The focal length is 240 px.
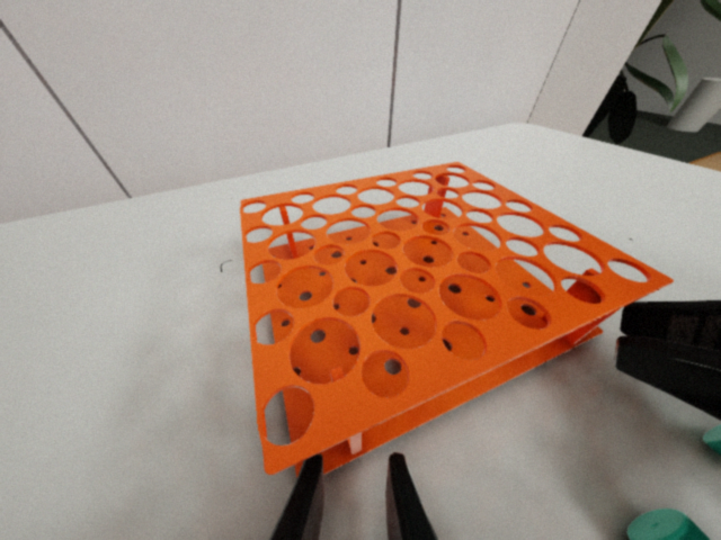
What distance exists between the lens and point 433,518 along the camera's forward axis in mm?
102

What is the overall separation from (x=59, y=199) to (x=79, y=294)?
21.3 cm

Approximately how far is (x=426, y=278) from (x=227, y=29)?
1.165 ft

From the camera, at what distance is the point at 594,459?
116mm

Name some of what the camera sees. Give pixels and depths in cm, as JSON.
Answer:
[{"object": "orange test tube rack", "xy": [340, 419], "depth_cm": 7.8}]

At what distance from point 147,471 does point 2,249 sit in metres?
0.30

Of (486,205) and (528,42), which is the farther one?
(528,42)

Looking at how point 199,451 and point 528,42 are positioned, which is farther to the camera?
point 528,42

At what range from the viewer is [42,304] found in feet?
0.60

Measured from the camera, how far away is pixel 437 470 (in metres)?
0.11

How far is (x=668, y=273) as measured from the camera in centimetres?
20.5

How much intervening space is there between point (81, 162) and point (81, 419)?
1.046ft

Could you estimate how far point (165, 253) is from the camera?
0.23 meters

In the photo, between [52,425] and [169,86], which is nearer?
[52,425]

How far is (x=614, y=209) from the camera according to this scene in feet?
0.92

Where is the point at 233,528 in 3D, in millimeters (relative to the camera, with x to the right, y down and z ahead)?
(-53, 109, 100)

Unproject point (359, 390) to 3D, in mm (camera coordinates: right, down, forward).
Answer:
(0, 43, 85)

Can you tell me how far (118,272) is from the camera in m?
0.21
